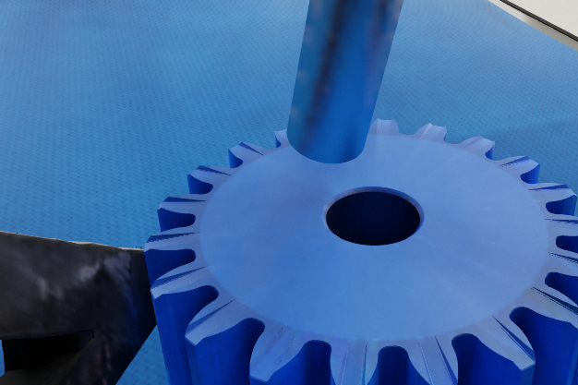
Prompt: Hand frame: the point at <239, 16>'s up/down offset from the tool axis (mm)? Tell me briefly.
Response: Should be 49 millimeters up.

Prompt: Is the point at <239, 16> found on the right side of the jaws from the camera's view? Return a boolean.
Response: false

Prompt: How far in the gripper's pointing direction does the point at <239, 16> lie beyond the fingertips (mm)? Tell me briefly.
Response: The point at <239, 16>: 231 millimeters.

